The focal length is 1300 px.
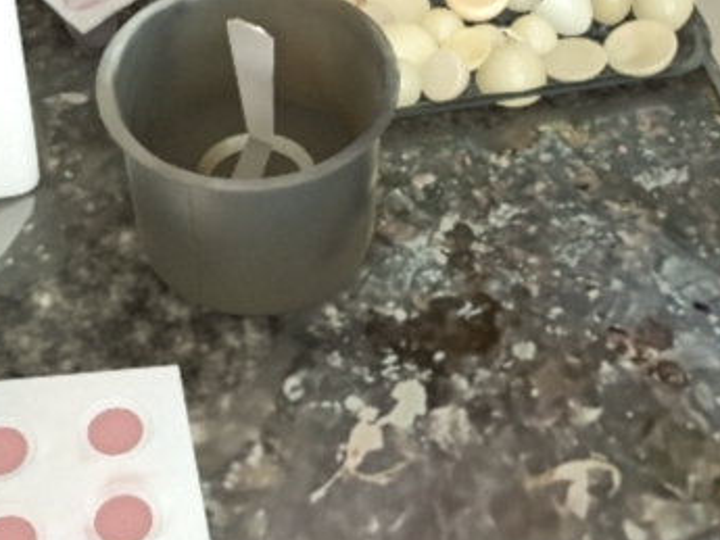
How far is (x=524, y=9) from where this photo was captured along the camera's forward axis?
0.956 metres

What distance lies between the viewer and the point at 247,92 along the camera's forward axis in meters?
0.732

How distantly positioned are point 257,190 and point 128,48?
138mm

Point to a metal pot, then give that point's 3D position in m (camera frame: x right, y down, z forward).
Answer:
(245, 232), at (-0.065, -0.021, 0.731)

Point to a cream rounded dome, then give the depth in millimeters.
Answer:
(589, 63), 916 millimeters

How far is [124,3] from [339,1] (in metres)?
0.196

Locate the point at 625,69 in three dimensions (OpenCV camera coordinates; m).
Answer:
(0.180, -0.136, 0.912)

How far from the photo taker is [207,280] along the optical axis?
0.772m

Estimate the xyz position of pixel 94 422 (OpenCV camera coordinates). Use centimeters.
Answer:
(-14.6, 8.4, 70.9)

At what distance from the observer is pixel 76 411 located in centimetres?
70.8

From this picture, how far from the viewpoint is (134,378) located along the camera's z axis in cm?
72.2

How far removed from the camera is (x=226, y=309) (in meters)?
0.792

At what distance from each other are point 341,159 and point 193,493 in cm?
19.5

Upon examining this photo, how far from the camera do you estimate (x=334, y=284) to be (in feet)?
2.630

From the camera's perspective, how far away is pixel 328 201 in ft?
2.412
